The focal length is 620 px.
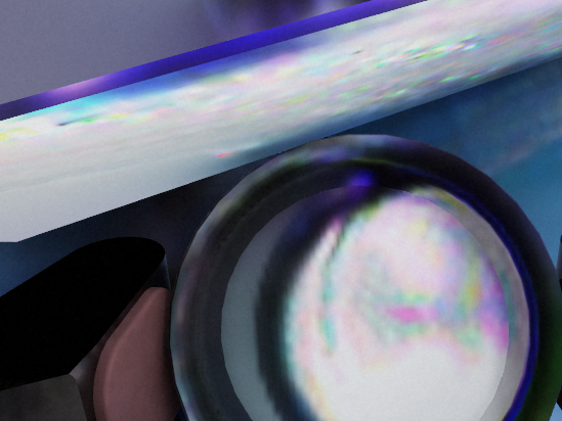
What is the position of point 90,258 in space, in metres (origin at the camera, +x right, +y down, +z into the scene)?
(-0.038, 0.010, 0.129)

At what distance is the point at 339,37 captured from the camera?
0.104 meters

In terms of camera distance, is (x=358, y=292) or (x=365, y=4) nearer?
(x=365, y=4)

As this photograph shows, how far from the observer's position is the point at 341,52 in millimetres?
111

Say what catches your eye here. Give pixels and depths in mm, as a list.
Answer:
- cylinder (421, 361): 123 mm

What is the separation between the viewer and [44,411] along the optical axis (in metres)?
0.096

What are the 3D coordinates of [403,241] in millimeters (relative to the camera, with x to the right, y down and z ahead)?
(26, 7, 127)

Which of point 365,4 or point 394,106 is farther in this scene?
point 394,106

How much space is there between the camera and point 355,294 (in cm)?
12.6

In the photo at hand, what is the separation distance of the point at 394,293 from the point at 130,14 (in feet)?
0.397

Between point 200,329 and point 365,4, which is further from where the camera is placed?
point 200,329

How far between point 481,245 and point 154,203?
98 mm

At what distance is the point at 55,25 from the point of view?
0.632 feet

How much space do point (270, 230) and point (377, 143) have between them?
0.095ft

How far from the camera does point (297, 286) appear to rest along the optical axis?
128mm

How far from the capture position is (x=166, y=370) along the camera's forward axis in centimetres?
12.3

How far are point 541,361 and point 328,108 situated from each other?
0.244ft

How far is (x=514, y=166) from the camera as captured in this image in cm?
17.6
